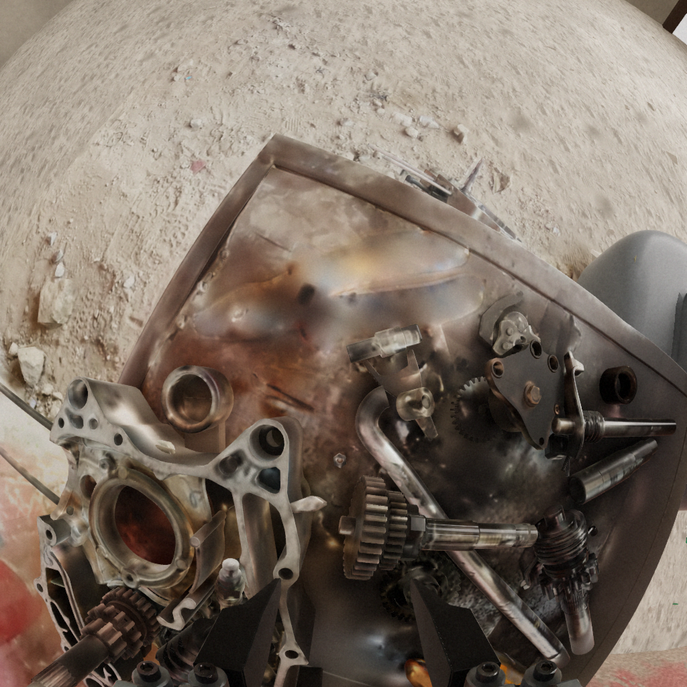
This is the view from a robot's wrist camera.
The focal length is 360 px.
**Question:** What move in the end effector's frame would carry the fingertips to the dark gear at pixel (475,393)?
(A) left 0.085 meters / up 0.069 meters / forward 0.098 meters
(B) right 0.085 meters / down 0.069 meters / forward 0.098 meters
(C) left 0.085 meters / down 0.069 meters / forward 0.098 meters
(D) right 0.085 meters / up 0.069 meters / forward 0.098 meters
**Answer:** (D) right 0.085 meters / up 0.069 meters / forward 0.098 meters

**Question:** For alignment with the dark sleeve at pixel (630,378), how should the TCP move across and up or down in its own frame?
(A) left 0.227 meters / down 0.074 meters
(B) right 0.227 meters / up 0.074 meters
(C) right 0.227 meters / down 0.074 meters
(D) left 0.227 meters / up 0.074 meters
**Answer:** (B) right 0.227 meters / up 0.074 meters

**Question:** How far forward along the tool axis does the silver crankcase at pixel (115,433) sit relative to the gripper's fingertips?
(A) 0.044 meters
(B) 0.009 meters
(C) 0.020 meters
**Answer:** (A) 0.044 meters

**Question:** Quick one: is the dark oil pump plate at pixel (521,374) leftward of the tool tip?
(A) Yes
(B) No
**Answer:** (B) No

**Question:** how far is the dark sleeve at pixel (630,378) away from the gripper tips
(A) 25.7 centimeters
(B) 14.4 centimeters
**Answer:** (A) 25.7 centimeters

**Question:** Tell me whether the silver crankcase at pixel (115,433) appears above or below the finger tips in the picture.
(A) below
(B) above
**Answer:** (B) above

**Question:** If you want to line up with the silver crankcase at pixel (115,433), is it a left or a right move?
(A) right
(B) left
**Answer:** (B) left

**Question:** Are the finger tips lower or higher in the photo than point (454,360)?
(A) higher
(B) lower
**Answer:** (B) lower

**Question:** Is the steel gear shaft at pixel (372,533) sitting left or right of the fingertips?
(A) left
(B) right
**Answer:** (B) right

